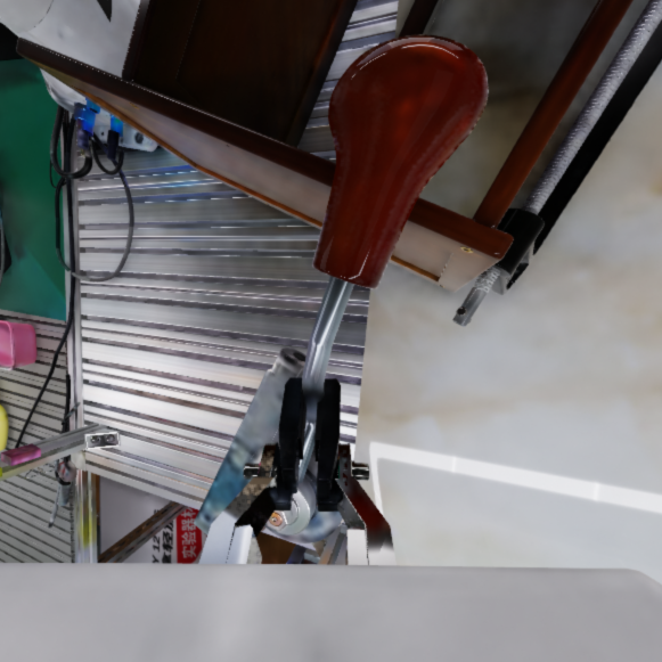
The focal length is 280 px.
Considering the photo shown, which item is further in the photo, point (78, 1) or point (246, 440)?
point (78, 1)

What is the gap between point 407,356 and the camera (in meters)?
0.345

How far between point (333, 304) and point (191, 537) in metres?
1.328

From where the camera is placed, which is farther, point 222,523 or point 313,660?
point 222,523

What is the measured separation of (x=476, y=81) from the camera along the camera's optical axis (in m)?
0.084

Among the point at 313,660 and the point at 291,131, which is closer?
the point at 313,660

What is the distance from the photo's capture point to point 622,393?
0.937ft

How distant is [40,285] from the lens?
601 mm

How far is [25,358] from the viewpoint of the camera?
59.8 cm

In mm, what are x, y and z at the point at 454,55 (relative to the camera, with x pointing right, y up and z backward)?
(33, 74, -81)

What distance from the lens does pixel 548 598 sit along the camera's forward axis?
2.62 inches

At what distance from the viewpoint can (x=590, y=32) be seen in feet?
0.406

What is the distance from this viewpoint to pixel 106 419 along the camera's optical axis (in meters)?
0.507

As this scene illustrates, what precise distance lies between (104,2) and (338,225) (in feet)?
1.448

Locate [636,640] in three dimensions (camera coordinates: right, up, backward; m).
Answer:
(0.067, -0.069, -0.060)

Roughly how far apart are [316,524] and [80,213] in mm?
629

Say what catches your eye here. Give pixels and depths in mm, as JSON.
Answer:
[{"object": "pink basket", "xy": [16, 349], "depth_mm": 582}]

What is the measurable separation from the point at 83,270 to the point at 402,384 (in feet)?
1.938
